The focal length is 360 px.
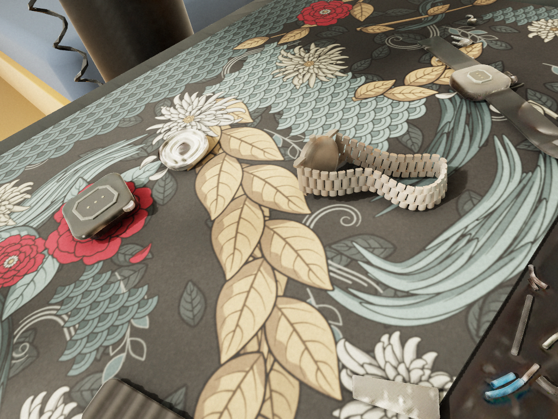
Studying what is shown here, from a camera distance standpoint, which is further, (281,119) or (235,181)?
(281,119)

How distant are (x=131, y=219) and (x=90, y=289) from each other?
4.9 centimetres

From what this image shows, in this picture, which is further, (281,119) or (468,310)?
(281,119)

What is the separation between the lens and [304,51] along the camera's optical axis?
0.331 m

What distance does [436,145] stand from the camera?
0.225 meters

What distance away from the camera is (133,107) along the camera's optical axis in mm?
314

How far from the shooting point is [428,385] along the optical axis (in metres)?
0.140

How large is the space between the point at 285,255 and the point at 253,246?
0.064 feet

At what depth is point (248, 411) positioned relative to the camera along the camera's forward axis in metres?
0.145

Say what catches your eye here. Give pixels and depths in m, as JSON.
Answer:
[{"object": "blue scrap", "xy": [521, 382], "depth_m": 0.136}, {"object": "flat rectangular plate", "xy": [423, 403], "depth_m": 0.134}, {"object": "long thin cylinder", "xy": [517, 341], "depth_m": 0.145}, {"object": "wristwatch", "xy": [317, 150], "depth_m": 0.198}, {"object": "dark grey square watch", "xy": [111, 195], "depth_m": 0.223}]

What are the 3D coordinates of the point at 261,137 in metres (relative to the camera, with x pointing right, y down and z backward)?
(-0.012, -0.052, -0.258)

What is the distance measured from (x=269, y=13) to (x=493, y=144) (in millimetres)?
290

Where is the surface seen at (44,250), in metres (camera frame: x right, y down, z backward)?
(-0.143, 0.025, -0.220)

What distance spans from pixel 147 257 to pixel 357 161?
5.24 inches

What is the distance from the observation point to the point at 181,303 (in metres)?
0.181

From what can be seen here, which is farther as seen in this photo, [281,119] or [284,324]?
[281,119]

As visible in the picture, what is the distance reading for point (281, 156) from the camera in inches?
9.49

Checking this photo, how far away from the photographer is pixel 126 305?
18.5 centimetres
